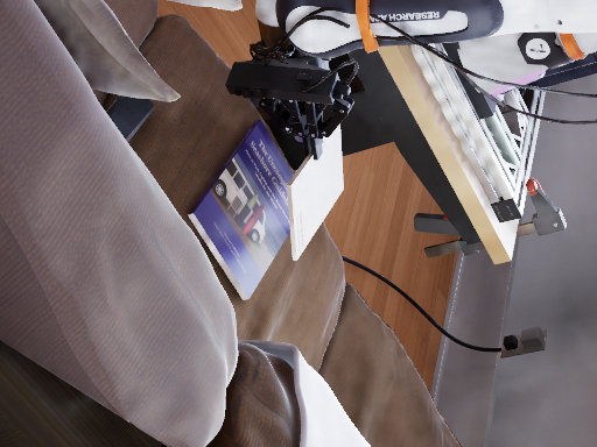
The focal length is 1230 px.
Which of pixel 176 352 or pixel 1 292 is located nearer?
pixel 1 292

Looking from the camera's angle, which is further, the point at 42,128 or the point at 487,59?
the point at 487,59

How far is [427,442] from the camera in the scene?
2.076 meters

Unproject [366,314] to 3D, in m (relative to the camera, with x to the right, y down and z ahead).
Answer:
(0.113, 0.151, 2.032)

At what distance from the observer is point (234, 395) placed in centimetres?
99.6

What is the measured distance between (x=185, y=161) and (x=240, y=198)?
0.103 m

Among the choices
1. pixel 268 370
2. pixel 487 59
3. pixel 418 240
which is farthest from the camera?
pixel 418 240

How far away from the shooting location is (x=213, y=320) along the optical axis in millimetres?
942

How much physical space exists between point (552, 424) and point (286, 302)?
142.2 cm

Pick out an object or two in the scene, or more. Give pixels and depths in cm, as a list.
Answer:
- thin white rectangular slab [314, 178]: 169.2 cm
- dark remote [141, 107]: 159.6 cm
- purple guidebook [257, 210]: 174.1 cm

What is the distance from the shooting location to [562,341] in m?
3.200

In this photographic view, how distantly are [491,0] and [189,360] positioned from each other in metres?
0.615

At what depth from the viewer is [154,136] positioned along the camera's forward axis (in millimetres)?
1614

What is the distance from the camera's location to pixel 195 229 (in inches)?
64.70

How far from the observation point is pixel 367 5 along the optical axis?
135.3cm

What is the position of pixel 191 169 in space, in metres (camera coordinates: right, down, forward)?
(-0.144, -0.073, 1.664)

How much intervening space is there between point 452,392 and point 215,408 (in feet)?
7.840

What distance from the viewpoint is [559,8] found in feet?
4.324
